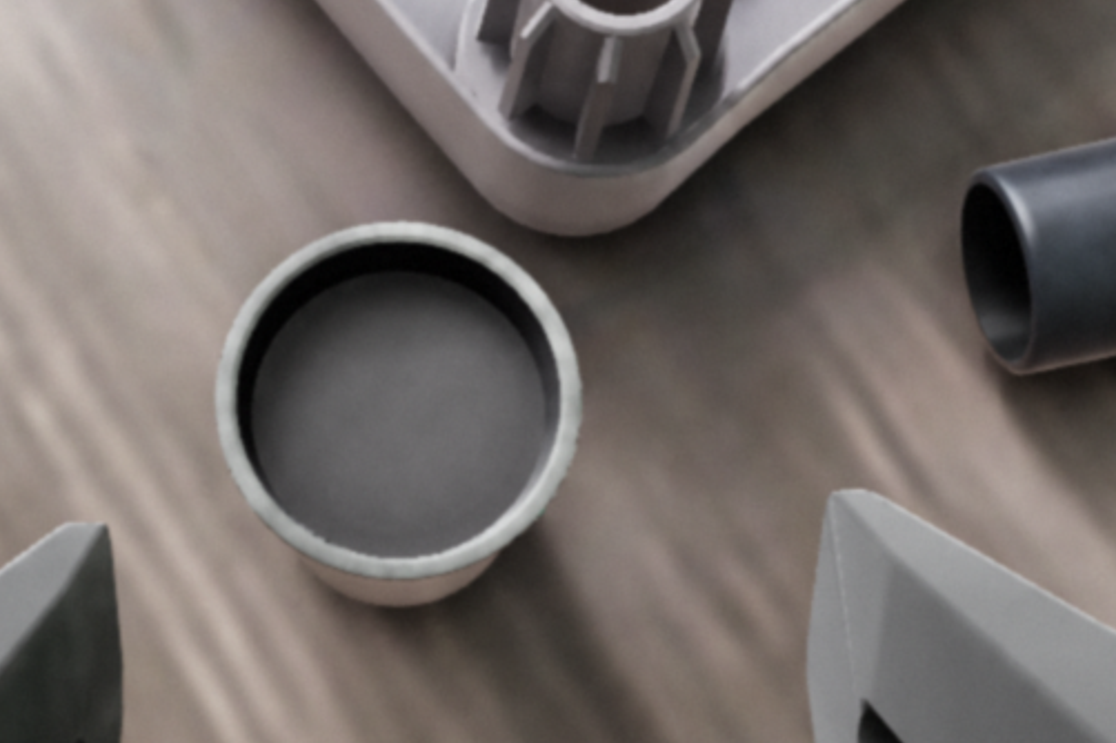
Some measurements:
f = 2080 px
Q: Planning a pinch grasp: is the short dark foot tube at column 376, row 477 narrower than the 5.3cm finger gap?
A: Yep
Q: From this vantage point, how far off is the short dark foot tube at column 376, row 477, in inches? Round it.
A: Seen from the camera, the short dark foot tube at column 376, row 477 lies at a depth of 6in.
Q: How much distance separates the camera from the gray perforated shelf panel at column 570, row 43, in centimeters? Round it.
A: The distance from the camera to the gray perforated shelf panel at column 570, row 43 is 17cm.
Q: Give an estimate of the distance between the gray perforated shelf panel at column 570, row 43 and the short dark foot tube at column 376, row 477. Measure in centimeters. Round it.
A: Taking depth into account, the gray perforated shelf panel at column 570, row 43 and the short dark foot tube at column 376, row 477 are 4cm apart.
